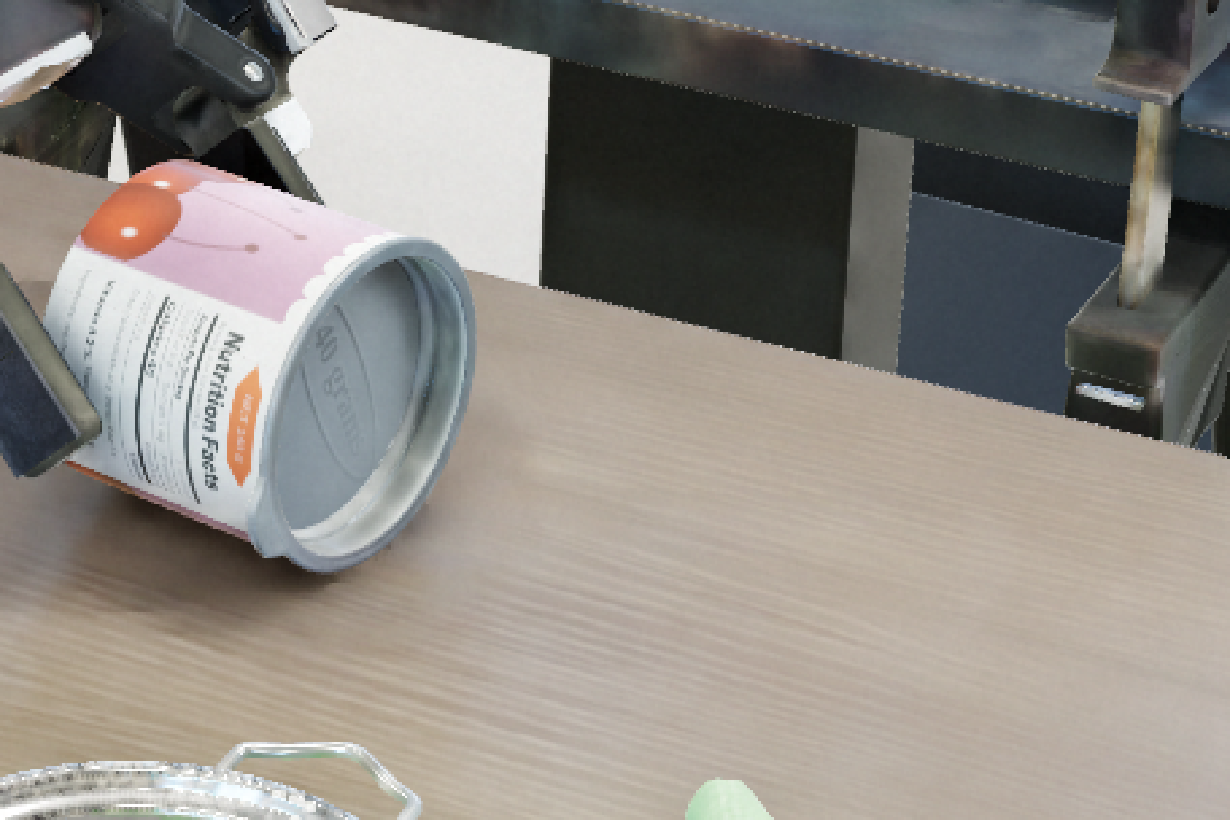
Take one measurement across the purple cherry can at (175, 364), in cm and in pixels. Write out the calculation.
Physical size ≈ 6.3 cm
Edges: (113, 485), (267, 186)
Size in pixels = √((267 - 113)² + (485 - 186)²) = 336 px
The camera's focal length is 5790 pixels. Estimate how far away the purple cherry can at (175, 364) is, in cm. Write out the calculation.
Distance from the camera = focal length · physical size / size in pixels = 5790 · 6.3 / 336 = 108.6 cm
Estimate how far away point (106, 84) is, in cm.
113.3
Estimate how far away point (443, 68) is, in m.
2.959
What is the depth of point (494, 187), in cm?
283.8
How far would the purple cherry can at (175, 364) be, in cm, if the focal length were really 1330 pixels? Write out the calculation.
Distance from the camera = focal length · physical size / size in pixels = 1330 · 6.3 / 336 = 24.9 cm
